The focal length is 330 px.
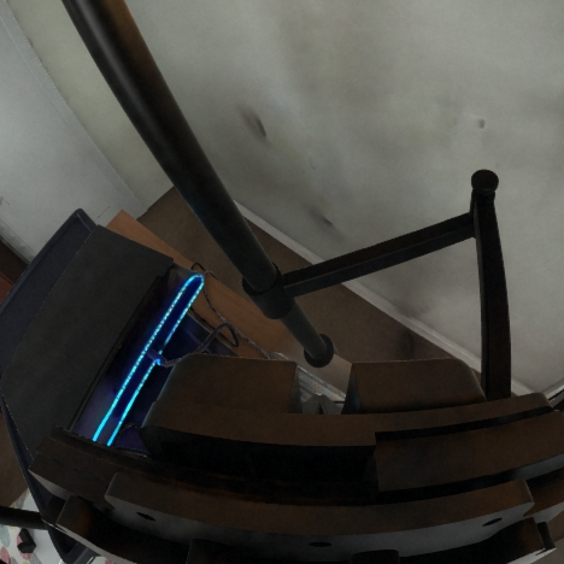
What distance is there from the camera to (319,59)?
522mm

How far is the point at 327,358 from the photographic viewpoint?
0.53 m

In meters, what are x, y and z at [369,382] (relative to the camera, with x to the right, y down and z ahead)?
(0.012, 0.015, 0.046)

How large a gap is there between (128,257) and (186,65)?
917 mm

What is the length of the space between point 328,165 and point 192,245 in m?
1.36

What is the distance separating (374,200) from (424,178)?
21.3 centimetres

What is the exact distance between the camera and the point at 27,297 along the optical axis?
57.6 cm

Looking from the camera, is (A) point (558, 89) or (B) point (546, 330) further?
(B) point (546, 330)

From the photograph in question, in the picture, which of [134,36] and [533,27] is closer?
[134,36]

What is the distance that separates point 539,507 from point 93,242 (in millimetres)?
596

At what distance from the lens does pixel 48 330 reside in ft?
1.41

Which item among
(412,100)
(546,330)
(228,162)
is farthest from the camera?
(228,162)

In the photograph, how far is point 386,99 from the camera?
488 mm

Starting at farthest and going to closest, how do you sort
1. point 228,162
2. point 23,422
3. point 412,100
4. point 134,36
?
1. point 228,162
2. point 412,100
3. point 23,422
4. point 134,36

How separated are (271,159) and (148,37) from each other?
30.81 inches

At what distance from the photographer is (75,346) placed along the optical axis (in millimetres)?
390

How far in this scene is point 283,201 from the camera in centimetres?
129.8

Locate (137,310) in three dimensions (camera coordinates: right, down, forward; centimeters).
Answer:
(-17.7, 4.0, 38.3)

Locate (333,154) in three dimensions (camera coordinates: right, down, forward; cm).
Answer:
(12.5, -31.2, 76.2)

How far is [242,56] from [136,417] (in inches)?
31.74

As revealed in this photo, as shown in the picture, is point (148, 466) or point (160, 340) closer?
point (148, 466)

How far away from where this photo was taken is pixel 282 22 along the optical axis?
50.0 cm

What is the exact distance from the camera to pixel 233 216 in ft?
0.83
